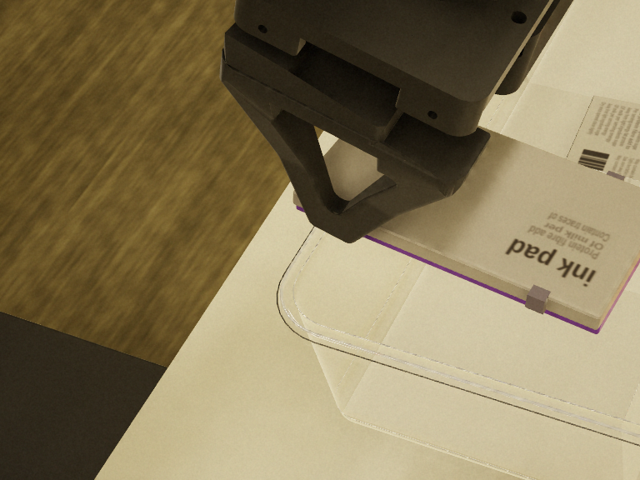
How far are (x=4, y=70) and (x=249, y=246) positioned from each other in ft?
4.349

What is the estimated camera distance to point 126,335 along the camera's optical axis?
60.93 inches

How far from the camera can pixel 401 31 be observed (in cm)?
35.2

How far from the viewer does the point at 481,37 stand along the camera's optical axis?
1.164ft

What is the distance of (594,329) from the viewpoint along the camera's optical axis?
41.5 centimetres

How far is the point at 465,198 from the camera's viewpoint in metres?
0.443

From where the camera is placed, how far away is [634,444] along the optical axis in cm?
43.5

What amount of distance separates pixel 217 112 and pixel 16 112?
0.241 metres

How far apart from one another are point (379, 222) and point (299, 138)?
0.034m

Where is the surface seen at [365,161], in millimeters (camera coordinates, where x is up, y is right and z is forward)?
(23, 13, 452)

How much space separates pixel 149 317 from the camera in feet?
5.117

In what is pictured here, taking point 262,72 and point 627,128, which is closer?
point 262,72

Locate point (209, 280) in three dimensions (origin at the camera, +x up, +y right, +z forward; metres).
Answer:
(-0.042, -0.114, 1.584)

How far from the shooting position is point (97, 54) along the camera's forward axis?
1.849m

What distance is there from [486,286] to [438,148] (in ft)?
0.228

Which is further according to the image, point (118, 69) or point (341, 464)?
point (118, 69)

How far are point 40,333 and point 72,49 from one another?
27.93 inches

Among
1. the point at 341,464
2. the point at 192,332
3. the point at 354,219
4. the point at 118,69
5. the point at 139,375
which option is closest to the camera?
the point at 354,219

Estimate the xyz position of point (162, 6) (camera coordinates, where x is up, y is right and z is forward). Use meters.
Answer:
(0.289, -0.195, 1.897)

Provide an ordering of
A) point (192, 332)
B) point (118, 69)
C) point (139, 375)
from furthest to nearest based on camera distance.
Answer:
point (118, 69), point (139, 375), point (192, 332)

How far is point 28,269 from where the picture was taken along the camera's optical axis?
5.329ft

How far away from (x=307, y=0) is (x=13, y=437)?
862 mm

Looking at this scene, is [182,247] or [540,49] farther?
[182,247]
